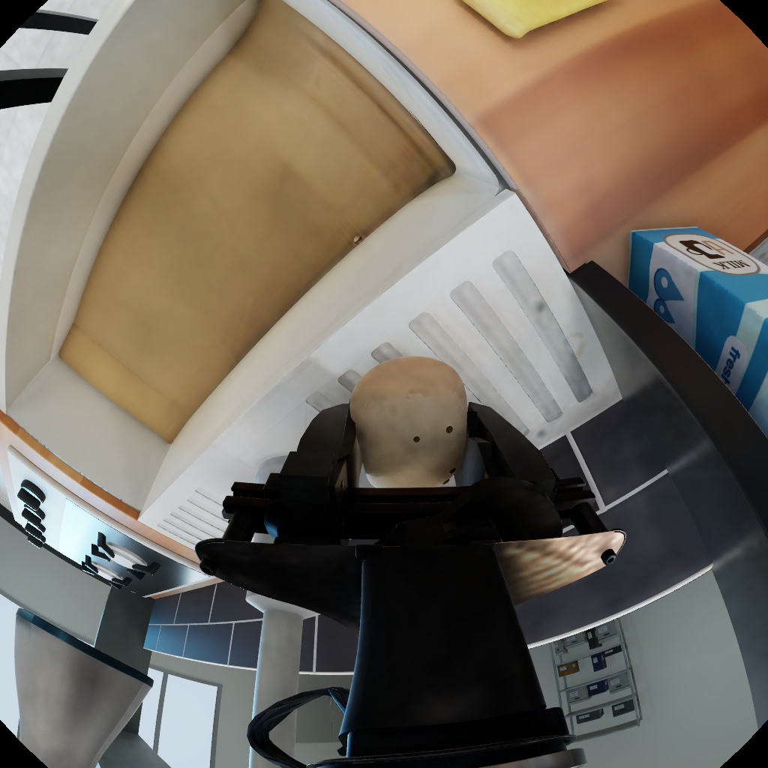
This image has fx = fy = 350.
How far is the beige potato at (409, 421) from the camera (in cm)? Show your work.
Real size: about 3.3 cm
Opposite edges: (354, 421), (466, 421)
Apparent size = 466 - 354 = 112 px
Distance = focal length * real size / apparent size = 350 * 3.3 / 112 = 10.3 cm
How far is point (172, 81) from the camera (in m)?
0.114
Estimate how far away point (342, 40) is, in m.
0.102
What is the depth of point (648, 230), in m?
0.097
